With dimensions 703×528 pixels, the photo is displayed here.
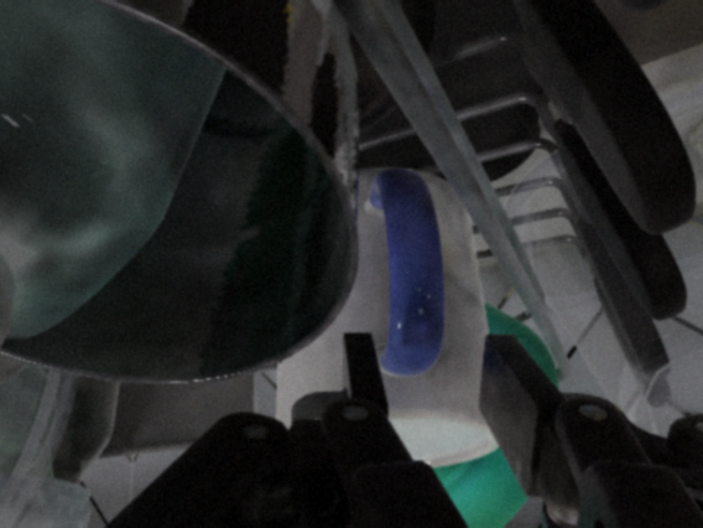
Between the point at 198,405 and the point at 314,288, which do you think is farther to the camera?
the point at 198,405

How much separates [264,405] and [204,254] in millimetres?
457

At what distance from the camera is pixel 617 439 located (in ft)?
0.382

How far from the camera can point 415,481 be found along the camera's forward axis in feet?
0.309

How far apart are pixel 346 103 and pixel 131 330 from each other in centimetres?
5.7

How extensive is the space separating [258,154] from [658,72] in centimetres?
26.6

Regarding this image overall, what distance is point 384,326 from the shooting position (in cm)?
21.6

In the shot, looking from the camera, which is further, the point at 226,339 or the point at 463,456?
the point at 463,456

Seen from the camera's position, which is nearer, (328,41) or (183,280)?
(328,41)

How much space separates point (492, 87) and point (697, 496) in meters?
0.215

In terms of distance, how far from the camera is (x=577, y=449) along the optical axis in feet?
0.373

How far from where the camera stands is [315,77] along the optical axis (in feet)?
0.225

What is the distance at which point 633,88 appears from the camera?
103 mm

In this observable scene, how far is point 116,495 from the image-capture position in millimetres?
609

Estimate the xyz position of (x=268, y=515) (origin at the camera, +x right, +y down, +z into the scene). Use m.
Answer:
(-0.014, 0.043, 0.112)

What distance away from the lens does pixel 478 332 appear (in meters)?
0.231

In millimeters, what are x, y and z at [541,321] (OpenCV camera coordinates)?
(61, 19, 218)
